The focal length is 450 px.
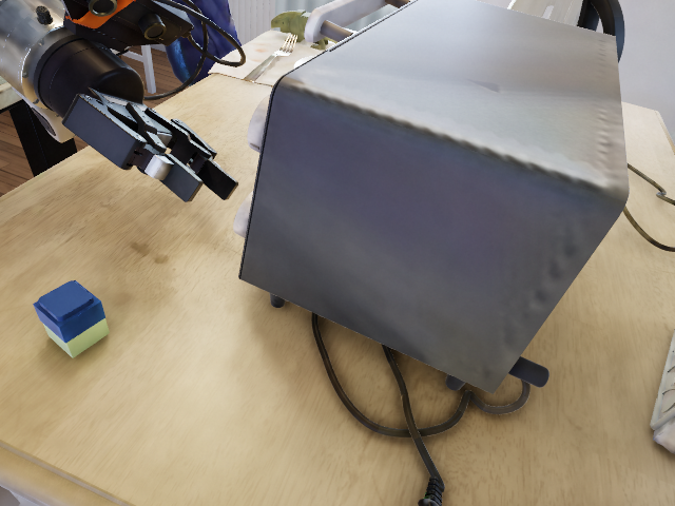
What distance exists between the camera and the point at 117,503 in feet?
0.905

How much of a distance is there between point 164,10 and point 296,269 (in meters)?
0.276

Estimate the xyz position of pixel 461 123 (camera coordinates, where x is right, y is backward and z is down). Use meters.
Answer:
(0.070, -0.256, -0.073)

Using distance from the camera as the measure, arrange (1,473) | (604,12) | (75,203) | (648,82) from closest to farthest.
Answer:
(1,473) < (75,203) < (604,12) < (648,82)

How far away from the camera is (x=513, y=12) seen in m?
0.482

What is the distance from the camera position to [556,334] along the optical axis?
0.427 meters

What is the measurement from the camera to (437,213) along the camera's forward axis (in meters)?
0.269

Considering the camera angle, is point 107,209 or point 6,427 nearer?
point 6,427

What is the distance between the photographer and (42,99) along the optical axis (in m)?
0.391

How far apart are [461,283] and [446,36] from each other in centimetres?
22.2

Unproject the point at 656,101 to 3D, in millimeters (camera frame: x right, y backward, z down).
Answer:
(1149, -1623, -545)

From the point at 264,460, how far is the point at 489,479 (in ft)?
0.520

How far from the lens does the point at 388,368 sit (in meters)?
0.373

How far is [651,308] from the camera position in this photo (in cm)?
47.4

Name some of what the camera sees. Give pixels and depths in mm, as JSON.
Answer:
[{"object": "blue toy brick", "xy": [72, 298], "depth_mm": 326}, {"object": "silver fork", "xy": [261, 67], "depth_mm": 774}, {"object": "toaster oven", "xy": [468, 194], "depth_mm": 253}, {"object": "power cord", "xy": [436, 491], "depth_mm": 294}]

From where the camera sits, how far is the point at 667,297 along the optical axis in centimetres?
49.0

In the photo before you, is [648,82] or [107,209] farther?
[648,82]

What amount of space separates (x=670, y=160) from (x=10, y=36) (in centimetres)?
90.7
